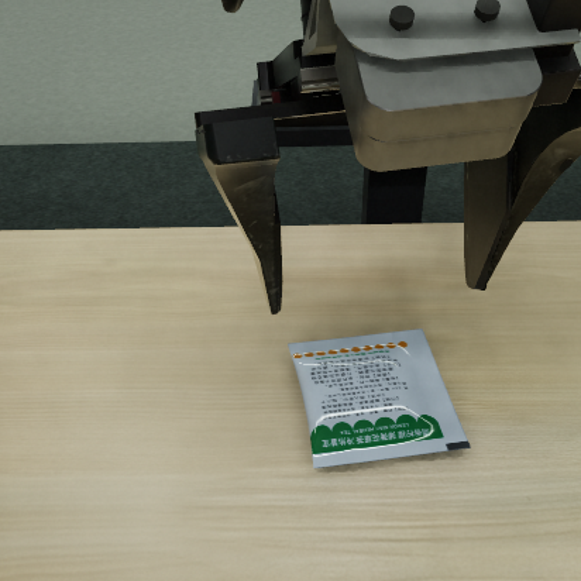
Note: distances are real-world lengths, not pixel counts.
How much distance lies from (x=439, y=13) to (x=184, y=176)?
1.67 m

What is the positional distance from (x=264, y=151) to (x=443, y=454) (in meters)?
0.17

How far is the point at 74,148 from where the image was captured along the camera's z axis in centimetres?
194.1

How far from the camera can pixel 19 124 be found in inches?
80.98

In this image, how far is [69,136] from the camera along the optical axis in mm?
2001

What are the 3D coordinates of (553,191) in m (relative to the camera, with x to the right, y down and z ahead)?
(0.580, -0.216, 1.735)

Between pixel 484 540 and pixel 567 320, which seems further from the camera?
pixel 567 320

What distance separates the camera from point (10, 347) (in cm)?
39.4

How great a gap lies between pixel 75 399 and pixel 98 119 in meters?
1.82

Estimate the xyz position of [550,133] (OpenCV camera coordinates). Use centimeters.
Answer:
(8.7, -5.2, 26.5)

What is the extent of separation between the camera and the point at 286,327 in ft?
1.31

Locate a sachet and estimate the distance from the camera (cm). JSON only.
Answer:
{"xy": [409, 395], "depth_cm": 34.9}

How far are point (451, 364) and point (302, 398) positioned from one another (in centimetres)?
7.7

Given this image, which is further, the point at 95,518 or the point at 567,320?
the point at 567,320

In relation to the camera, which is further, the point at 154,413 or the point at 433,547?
the point at 154,413

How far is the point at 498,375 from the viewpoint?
1.214ft

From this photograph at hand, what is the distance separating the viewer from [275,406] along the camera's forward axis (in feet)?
1.17

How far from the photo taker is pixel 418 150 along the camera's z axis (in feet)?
0.63
